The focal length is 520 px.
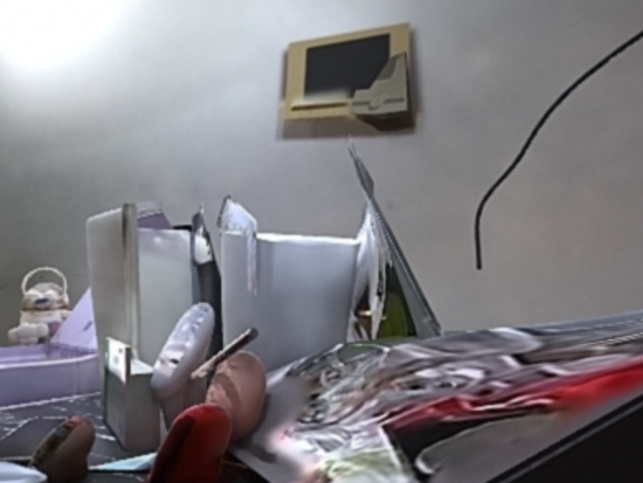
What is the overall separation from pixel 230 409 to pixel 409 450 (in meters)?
0.158

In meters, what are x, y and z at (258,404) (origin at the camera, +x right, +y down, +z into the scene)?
(-0.055, 0.139, 0.432)

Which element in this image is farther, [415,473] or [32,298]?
[32,298]

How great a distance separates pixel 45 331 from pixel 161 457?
609 millimetres

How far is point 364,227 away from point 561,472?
0.408m

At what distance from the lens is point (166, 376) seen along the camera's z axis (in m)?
0.456

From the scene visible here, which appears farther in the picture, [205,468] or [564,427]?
[205,468]

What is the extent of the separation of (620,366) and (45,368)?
628 millimetres

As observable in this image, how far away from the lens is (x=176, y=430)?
1.149 ft

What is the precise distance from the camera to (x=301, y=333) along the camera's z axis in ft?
1.851

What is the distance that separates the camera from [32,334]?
82.6cm

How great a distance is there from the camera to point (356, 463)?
0.329m

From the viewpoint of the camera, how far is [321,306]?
1.906 feet

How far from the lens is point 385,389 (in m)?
0.387

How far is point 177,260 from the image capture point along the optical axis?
2.612 ft

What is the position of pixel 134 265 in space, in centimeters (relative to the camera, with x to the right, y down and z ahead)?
(-20.8, 2.6, 54.2)

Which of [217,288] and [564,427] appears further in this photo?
[217,288]
